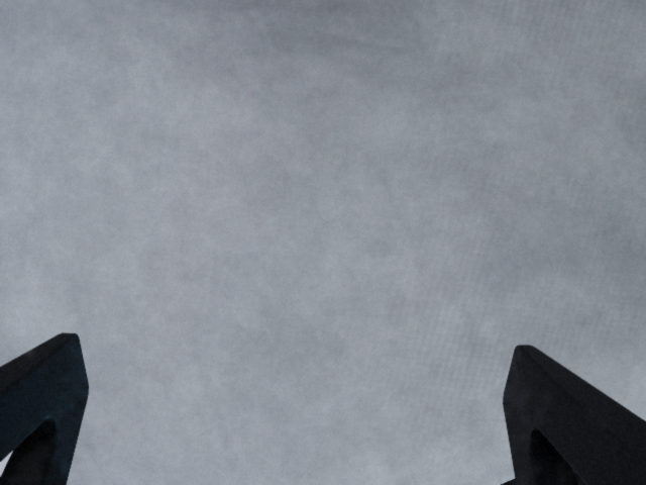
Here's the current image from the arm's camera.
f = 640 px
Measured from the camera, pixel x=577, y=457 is 0.088 m away.
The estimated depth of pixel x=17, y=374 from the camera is 0.092 m.
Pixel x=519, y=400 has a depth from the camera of 0.111 m.
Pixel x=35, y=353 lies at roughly 0.100 m from the camera.
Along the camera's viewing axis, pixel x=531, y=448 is 0.105 m out.
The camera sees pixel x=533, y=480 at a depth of 0.103 m.
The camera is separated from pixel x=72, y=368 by 0.110 m.
